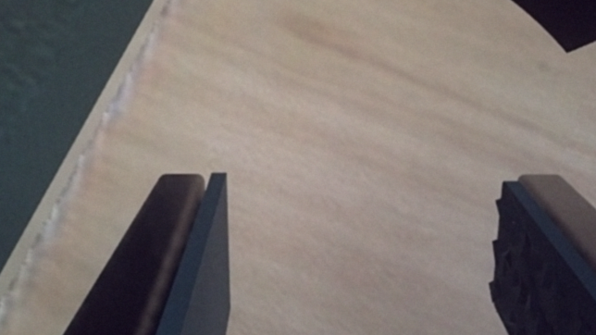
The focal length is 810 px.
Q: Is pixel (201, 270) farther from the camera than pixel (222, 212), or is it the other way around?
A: Pixel (222, 212).
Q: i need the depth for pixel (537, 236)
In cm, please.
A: 9.1 cm.
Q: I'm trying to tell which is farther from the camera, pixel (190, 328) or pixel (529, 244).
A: Pixel (529, 244).
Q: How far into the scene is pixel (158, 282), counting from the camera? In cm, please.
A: 7.6 cm.
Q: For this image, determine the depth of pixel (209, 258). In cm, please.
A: 8.8 cm.
